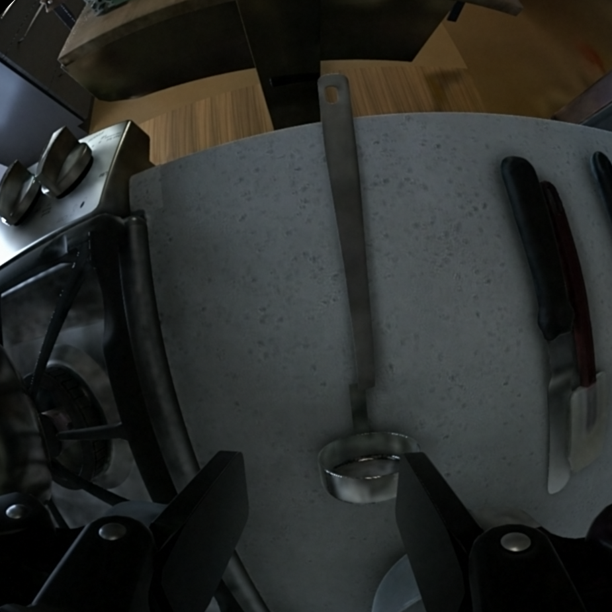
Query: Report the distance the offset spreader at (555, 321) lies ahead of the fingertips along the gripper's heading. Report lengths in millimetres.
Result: 97 millimetres in the pointing direction.
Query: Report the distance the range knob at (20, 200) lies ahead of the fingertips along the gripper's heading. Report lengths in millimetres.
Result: 69 millimetres in the pointing direction.
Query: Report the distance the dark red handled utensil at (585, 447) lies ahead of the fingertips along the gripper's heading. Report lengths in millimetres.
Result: 117 millimetres in the pointing direction.
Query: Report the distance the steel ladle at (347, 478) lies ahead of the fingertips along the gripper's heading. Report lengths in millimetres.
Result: 62 millimetres in the pointing direction.
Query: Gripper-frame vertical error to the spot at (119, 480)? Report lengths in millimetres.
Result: Shift 112 millimetres down.
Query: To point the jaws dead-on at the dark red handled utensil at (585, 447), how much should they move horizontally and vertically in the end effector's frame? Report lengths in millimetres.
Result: Shift 229 millimetres right and 69 millimetres down.
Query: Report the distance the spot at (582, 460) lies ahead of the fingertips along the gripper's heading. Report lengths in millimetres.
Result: 119 millimetres in the pointing direction.
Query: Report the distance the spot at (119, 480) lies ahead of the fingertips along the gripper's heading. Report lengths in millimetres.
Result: 152 millimetres in the pointing direction.
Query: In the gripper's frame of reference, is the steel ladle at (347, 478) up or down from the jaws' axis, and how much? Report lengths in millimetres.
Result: The gripper should go 32 millimetres down.
